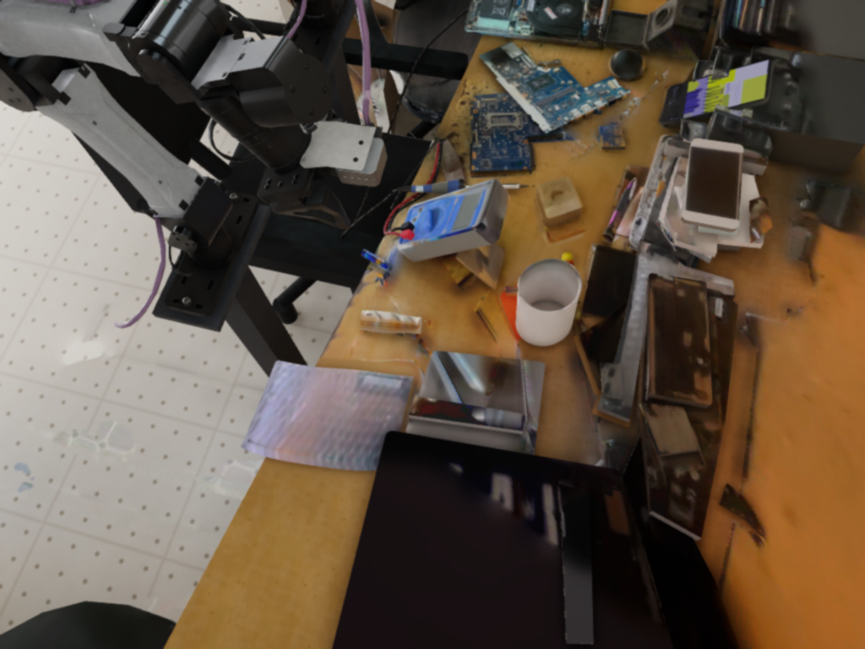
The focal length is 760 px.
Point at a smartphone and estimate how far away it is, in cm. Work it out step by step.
Position in the image: (739, 84)
Edges: (664, 109), (771, 79)
Size in the image = √((771 − 664)² + (109 − 79)²) = 111 px
True size ≈ 16.0 cm
Depth = focal length × true size ÷ size in the image = 760 × 16.0 ÷ 111 = 109.5 cm
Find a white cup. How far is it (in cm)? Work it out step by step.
Position in the image: (545, 291)
Edges: (546, 345), (551, 258)
Size in the image = √((551 − 546)² + (345 − 258)²) = 87 px
True size ≈ 12.2 cm
Depth = focal length × true size ÷ size in the image = 760 × 12.2 ÷ 87 = 106.6 cm
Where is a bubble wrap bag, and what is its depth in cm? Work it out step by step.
Position in the image: (361, 400)
Edges: (256, 408), (401, 425)
Size in the image = √((401 − 256)² + (425 − 408)²) = 146 px
True size ≈ 19.8 cm
Depth = focal length × true size ÷ size in the image = 760 × 19.8 ÷ 146 = 103.1 cm
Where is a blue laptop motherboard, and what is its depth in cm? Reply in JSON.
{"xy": [557, 96], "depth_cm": 121.0}
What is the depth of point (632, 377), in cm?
98.9
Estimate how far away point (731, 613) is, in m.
0.88
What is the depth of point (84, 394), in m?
1.89
